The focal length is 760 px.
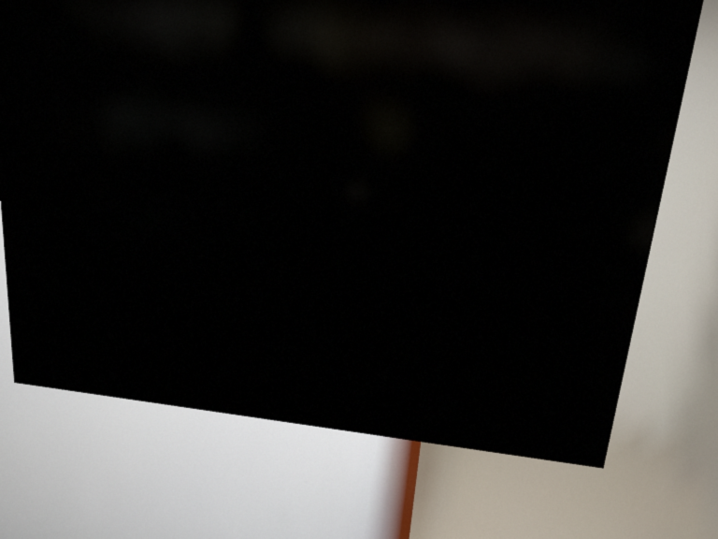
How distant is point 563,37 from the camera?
178.4 cm

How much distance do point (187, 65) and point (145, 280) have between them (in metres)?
0.61

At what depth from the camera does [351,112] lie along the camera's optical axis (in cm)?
190.8

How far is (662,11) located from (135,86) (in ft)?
4.25

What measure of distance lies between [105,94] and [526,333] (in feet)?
4.18

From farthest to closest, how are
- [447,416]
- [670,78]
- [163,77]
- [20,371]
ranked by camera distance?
[20,371] > [447,416] > [163,77] > [670,78]

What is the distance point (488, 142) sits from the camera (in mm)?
1883

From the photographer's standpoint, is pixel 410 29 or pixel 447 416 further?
pixel 447 416

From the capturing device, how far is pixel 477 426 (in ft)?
6.99

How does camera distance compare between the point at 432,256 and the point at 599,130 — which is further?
the point at 432,256

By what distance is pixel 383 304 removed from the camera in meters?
2.06

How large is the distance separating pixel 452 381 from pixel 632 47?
96.5cm

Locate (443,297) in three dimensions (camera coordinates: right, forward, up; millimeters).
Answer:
(225, 2025, -73)

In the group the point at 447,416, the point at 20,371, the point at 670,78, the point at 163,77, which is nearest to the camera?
the point at 670,78

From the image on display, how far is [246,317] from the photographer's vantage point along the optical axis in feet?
6.98

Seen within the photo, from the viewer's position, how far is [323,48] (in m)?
1.87

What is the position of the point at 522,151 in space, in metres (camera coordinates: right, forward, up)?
(0.403, 1.878, 0.292)

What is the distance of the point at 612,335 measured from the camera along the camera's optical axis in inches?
78.44

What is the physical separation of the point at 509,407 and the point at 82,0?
154.5 centimetres

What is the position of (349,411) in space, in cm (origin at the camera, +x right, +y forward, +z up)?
(-2.8, 217.3, -40.4)

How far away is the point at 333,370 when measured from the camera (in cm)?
213.9

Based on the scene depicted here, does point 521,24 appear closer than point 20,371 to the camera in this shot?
Yes

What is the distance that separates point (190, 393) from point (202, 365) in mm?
103
